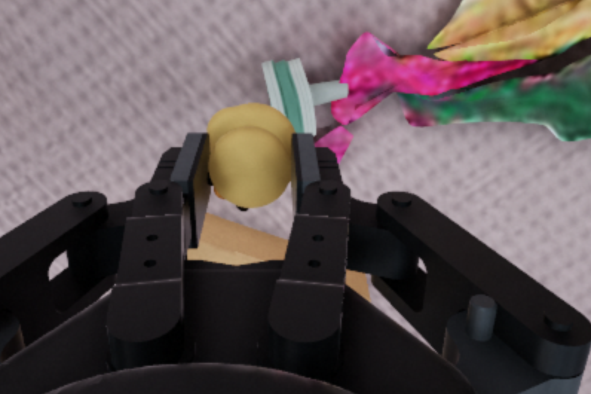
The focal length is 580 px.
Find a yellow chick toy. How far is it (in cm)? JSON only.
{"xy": [251, 133], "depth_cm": 18.2}
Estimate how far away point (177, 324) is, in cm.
9.4
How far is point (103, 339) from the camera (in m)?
0.10
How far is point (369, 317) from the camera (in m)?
0.11
